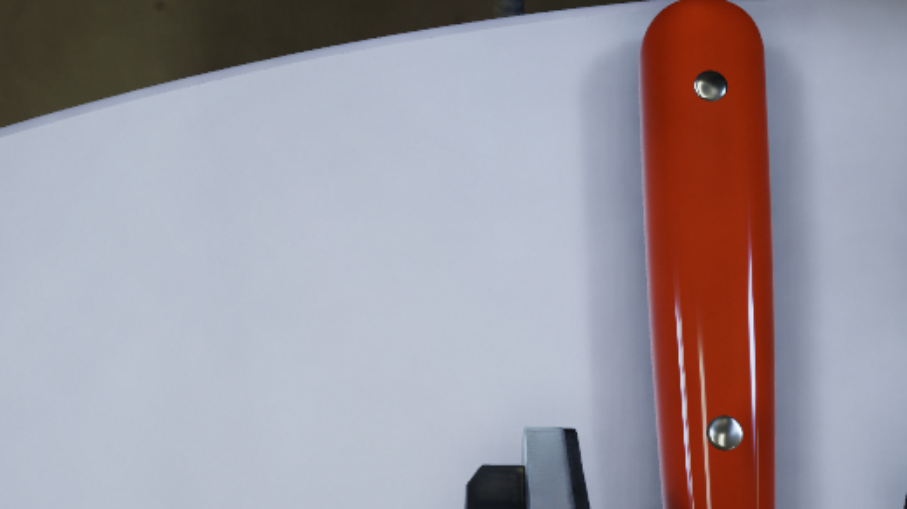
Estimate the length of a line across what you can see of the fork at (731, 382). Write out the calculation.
Actual size ~ 1.6 cm
Edges: (654, 386), (776, 381)
Size in pixels = sqrt((776 - 654)**2 + (386 - 381)**2) = 122 px
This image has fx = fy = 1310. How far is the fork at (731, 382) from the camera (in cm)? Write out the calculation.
Distance from the camera = focal length * actual size / size in pixels = 1310 * 1.6 / 122 = 17.2 cm
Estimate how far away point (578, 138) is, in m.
0.20
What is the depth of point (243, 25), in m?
1.02
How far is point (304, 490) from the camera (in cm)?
18.4
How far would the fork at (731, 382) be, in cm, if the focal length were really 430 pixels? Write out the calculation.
Distance from the camera = focal length * actual size / size in pixels = 430 * 1.6 / 122 = 5.6 cm
